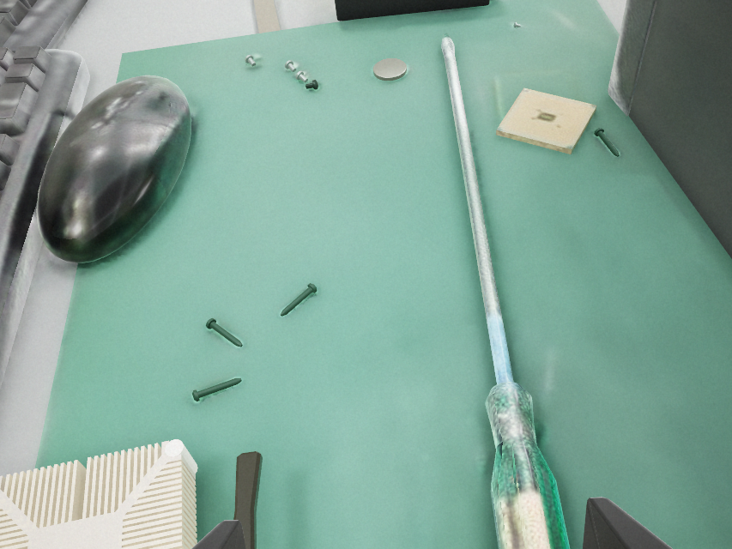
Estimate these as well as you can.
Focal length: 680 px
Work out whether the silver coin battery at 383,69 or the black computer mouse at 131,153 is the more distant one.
The silver coin battery is deeper.
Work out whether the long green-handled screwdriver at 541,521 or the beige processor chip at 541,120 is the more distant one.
The beige processor chip is deeper.
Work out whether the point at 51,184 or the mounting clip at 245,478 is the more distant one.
The point at 51,184 is deeper.
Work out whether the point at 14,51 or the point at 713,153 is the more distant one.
The point at 14,51 is deeper.
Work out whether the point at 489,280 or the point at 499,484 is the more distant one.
The point at 489,280 is deeper.
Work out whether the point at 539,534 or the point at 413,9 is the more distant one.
The point at 413,9 is deeper.
